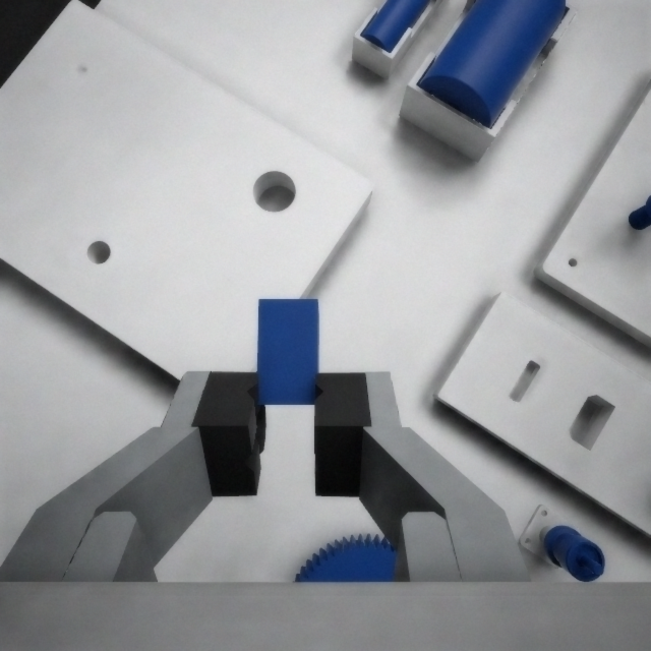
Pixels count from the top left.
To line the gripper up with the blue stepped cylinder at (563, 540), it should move nine centimetres right and eight centimetres down.
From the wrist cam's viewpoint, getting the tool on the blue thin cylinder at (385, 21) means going up.
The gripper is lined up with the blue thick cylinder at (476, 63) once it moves six centimetres right and six centimetres up.
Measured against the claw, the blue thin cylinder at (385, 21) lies right.
